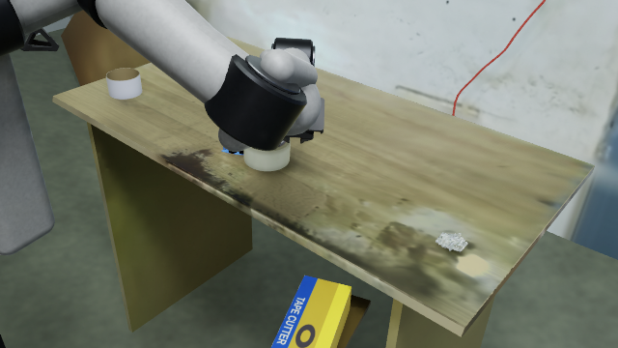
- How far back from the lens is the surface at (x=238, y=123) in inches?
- The surface at (x=238, y=123) appears at a camera distance of 21.4 inches.
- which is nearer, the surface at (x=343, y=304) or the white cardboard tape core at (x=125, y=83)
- Between the surface at (x=343, y=304) and the white cardboard tape core at (x=125, y=83), the one closer to the camera is the surface at (x=343, y=304).
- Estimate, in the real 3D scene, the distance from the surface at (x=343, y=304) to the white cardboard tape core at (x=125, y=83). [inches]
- The Euclidean distance from the surface at (x=343, y=304) to the white cardboard tape core at (x=125, y=83) measures 31.1 inches.
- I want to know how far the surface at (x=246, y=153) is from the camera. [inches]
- From where the picture was taken, the surface at (x=246, y=153) is about 44.8 inches away.
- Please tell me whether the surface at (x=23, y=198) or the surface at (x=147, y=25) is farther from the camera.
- Of the surface at (x=23, y=198) and the surface at (x=147, y=25), the one sitting further away is the surface at (x=23, y=198).
